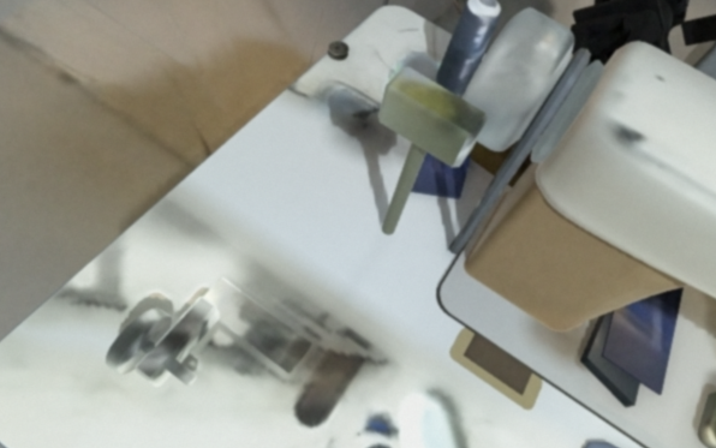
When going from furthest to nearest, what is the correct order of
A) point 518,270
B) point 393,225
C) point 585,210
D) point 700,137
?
1. point 393,225
2. point 518,270
3. point 585,210
4. point 700,137

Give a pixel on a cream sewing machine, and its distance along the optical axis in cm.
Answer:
(667, 175), 23.1 cm

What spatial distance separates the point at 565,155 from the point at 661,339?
0.228 m

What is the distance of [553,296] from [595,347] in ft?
0.205

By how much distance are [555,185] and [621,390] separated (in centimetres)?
19.5

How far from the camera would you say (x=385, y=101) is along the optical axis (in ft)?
0.939

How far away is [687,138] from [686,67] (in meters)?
0.058

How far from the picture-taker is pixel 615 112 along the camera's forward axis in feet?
0.785

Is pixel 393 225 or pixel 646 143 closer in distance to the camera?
pixel 646 143

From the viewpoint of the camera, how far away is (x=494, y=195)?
340 mm

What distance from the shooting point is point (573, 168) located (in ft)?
0.881

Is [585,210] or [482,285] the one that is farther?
[482,285]

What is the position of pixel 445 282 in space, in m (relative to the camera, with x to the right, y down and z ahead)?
(0.084, 0.048, 0.414)

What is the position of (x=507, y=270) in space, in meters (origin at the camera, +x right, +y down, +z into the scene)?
(0.129, 0.036, 0.383)

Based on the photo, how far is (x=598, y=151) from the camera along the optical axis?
24.7 centimetres

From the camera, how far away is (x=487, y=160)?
0.455 meters

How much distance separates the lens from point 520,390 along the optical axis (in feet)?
1.243

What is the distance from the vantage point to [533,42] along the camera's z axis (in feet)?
0.869
